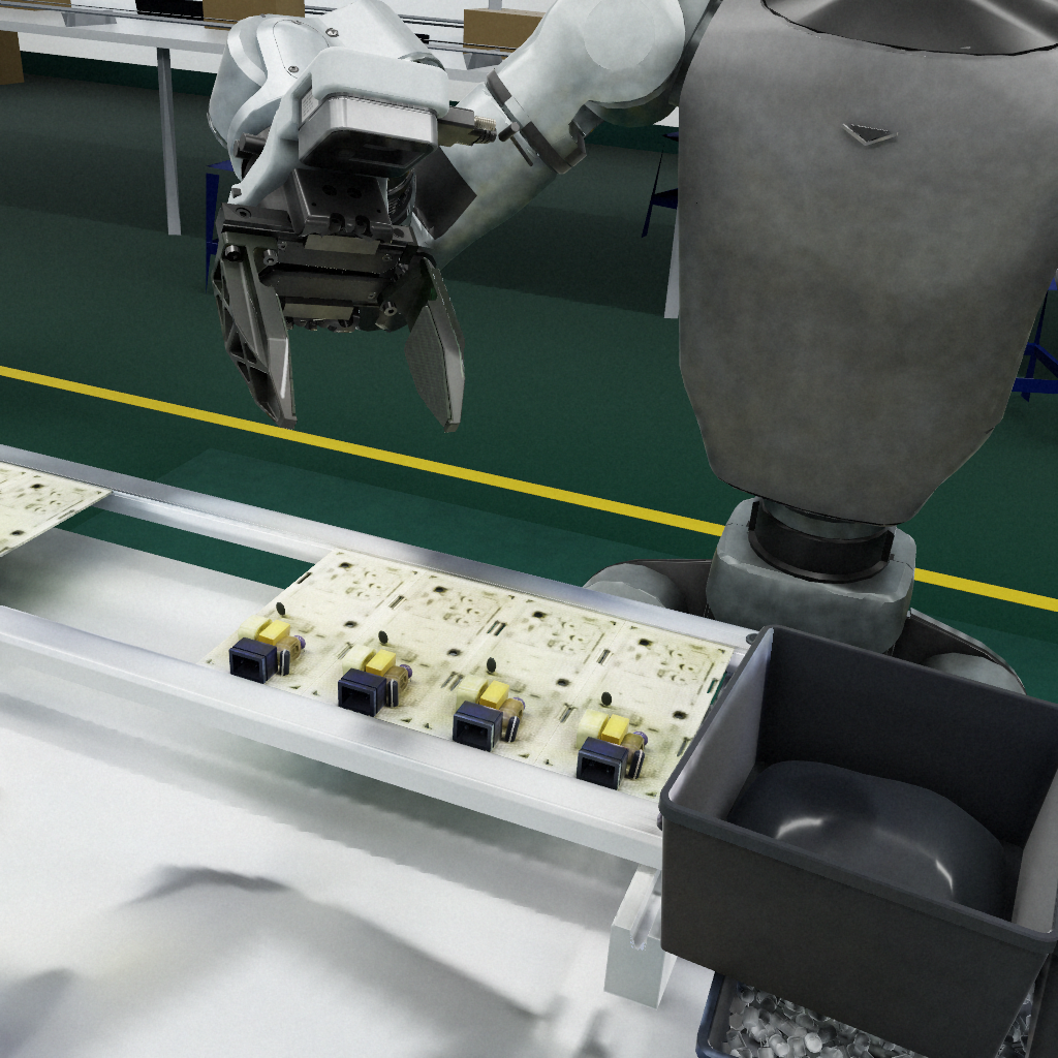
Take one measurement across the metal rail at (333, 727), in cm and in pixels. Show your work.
True size ≈ 2.8 cm
Edges: (322, 762), (340, 707)
Size in pixels = √((340 − 322)² + (762 − 707)²) = 58 px
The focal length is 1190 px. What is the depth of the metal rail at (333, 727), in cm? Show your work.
Distance from the camera = focal length × true size ÷ size in pixels = 1190 × 2.8 ÷ 58 = 57.4 cm
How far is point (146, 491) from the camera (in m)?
0.81
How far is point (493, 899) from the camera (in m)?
0.58
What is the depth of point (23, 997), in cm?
51.1
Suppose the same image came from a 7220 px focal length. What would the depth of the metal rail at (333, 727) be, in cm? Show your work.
Distance from the camera = focal length × true size ÷ size in pixels = 7220 × 2.8 ÷ 58 = 348.6 cm
